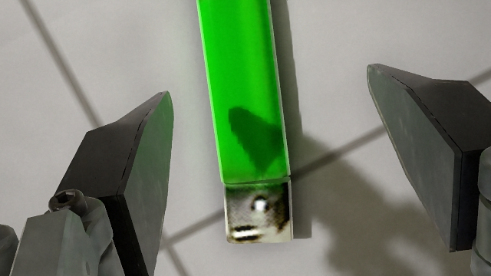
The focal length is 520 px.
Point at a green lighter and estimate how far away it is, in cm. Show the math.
Pixel: (241, 61)
Edges: (213, 124), (283, 115)
Span in pixels = √((283 - 213)² + (124 - 115)²) = 71 px
Actual span ≈ 2.3 cm
Distance = focal length × actual span / span in pixels = 520 × 2.3 / 71 = 16.8 cm
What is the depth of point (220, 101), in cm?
16.5
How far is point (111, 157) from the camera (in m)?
0.096
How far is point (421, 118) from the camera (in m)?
0.097
